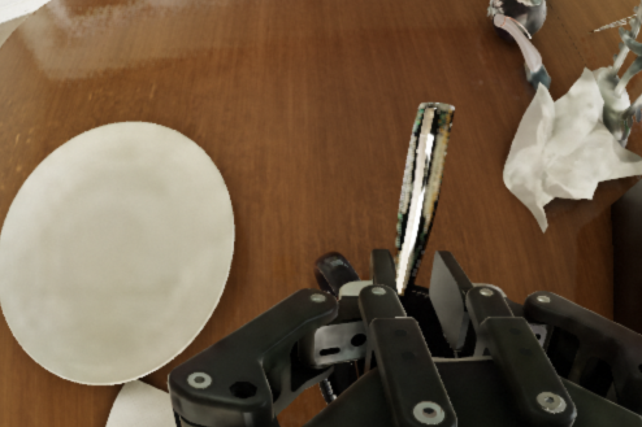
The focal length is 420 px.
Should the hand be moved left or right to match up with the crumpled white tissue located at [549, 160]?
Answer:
right
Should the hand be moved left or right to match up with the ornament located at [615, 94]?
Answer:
right
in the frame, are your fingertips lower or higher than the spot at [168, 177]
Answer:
lower
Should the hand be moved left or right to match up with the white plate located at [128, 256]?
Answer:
left
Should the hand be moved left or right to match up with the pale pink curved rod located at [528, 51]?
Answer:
right
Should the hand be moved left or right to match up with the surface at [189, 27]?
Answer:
left
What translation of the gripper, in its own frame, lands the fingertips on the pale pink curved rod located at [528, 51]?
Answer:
right: 16.4 cm, up: 11.9 cm and forward: 24.9 cm
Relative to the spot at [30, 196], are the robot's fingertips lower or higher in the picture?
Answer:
lower
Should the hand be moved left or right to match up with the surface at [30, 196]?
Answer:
left
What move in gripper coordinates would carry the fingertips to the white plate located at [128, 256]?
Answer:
left: 19.2 cm, down: 4.6 cm and forward: 11.2 cm
